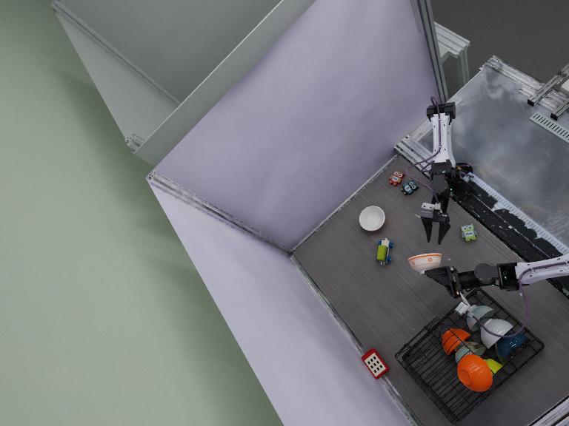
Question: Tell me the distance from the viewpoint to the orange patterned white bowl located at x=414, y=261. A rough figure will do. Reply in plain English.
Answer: 1.4 m, roughly.

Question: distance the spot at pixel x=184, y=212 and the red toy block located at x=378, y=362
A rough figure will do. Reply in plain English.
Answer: About 1.0 m.

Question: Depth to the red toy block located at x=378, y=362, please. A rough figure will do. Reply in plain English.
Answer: About 1.6 m from the camera.

